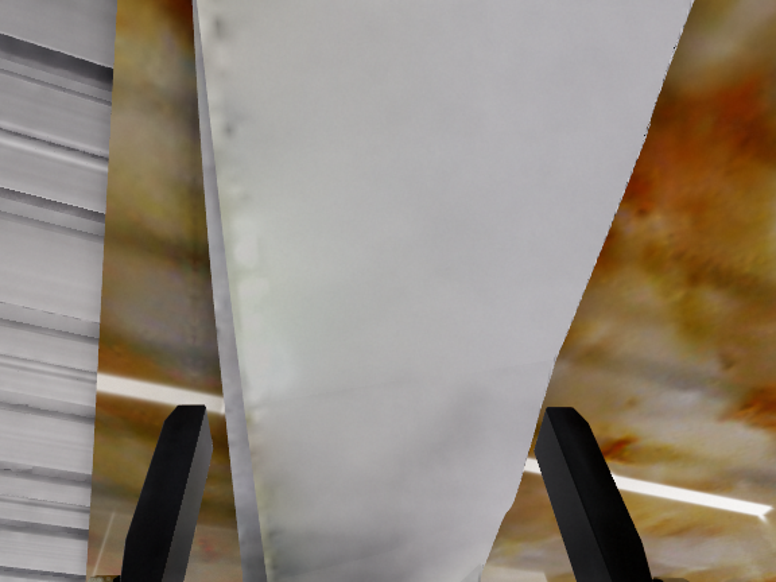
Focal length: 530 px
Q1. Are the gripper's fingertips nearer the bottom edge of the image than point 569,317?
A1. Yes

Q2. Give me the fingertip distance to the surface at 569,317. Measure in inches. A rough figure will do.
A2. ~3 inches

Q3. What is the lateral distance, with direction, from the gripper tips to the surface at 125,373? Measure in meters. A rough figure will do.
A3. Left: 0.08 meters

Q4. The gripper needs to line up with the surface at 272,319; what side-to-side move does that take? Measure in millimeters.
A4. Left: 26 millimeters

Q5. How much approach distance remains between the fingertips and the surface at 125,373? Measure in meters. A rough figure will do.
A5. ~0.04 meters

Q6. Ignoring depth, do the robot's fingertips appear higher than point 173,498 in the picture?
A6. Yes

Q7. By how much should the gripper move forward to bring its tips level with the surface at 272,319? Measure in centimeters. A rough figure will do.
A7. ~1 centimeter

